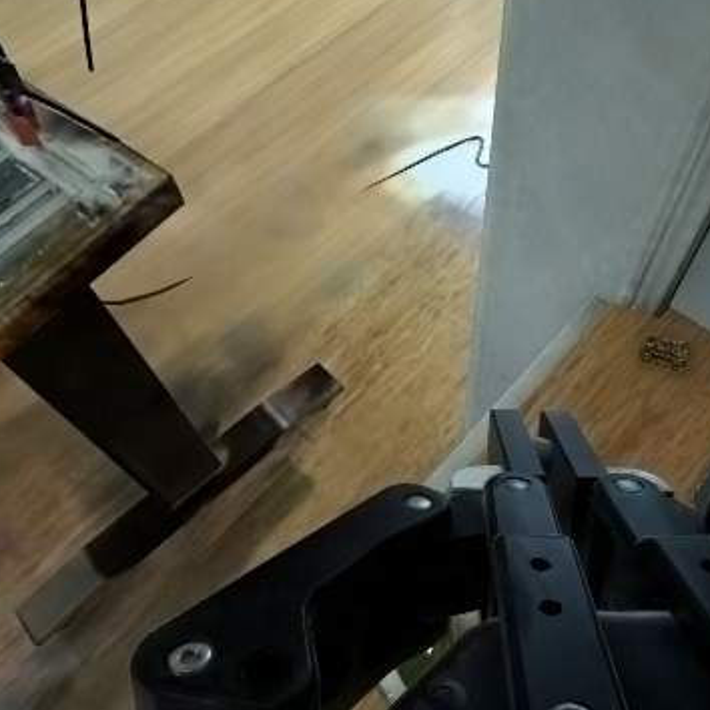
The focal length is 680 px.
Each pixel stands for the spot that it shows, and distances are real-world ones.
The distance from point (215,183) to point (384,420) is 0.75m.
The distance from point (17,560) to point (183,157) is 0.98m.
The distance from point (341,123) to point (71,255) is 1.22m.
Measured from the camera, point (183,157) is 1.69m away.
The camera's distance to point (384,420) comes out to 1.28m.
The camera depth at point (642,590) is 0.10m.
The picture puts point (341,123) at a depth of 1.70m.
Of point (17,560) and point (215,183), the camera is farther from point (215,183).
